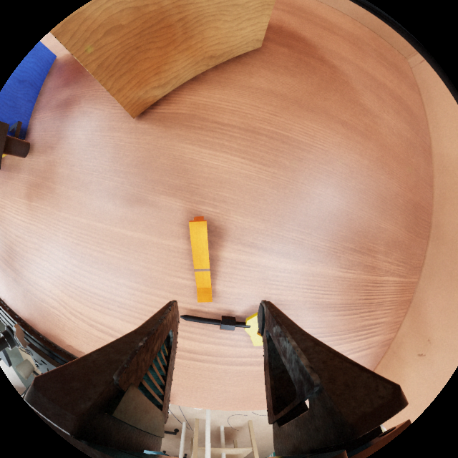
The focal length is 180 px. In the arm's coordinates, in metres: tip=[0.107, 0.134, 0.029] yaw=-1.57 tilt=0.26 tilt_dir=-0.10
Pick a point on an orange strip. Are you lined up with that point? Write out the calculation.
Orange strip: at (200, 241)
Going straight down, the gripper lands at: (217, 267)
Gap right in the image ≈ -0.016 m
Gap up in the image ≈ 0.027 m
Image right, in the arm's axes = (cos(yaw), sin(yaw)) = (cos(-1.57), sin(-1.57)) = (0.001, -1.000)
Image up, in the arm's axes = (-sin(yaw), cos(yaw)) = (1.000, 0.001)
Move = gap right × image right + gap up × image up = -0.016 × (0.001, -1.000) + 0.027 × (1.000, 0.001) = (0.027, 0.016) m
Target = tip + move = (0.107, 0.134) + (0.027, 0.016) = (0.134, 0.150) m
Length of the move = √(0.027² + 0.016²) = 0.031 m
Lined up (within 0.02 m)? 0.031 ≥ 0.02, so no
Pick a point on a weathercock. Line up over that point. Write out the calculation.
Weathercock: at (252, 325)
Going straight down, the gripper lands at: (217, 267)
Gap right in the image ≈ 0.034 m
Gap up in the image ≈ -0.058 m
Image right, in the arm's axes = (cos(yaw), sin(yaw)) = (cos(-1.57), sin(-1.57)) = (0.001, -1.000)
Image up, in the arm's axes = (-sin(yaw), cos(yaw)) = (1.000, 0.001)
Move = gap right × image right + gap up × image up = 0.034 × (0.001, -1.000) + (-0.058) × (1.000, 0.001) = (-0.058, -0.034) m
Target = tip + move = (0.107, 0.134) + (-0.058, -0.034) = (0.049, 0.100) m
Length of the move = √((-0.058)² + (-0.034)²) = 0.067 m
Lined up before the move (within 0.02 m)? 0.067 ≥ 0.02, so no
